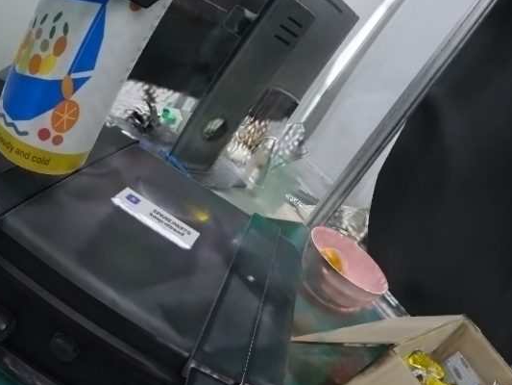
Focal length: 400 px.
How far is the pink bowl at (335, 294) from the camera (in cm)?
59.1
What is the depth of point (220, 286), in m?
0.27
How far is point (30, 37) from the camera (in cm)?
14.6
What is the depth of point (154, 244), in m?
0.26
